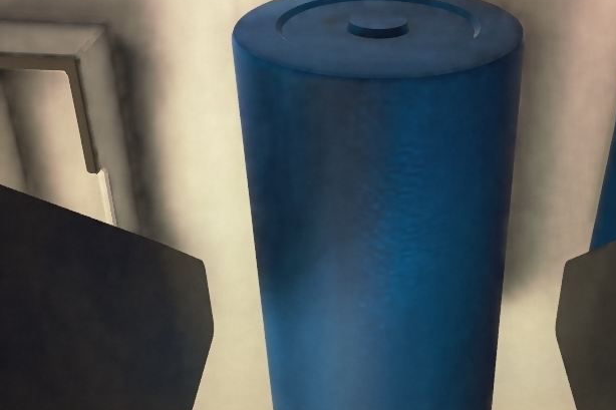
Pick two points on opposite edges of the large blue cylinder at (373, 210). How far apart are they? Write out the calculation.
Physical size ≈ 3.0 cm
Edges: (250, 210), (509, 210)
Size in the image = 509 - 250 = 259 px
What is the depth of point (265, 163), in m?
0.082
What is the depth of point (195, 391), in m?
0.089
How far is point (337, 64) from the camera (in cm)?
7.3
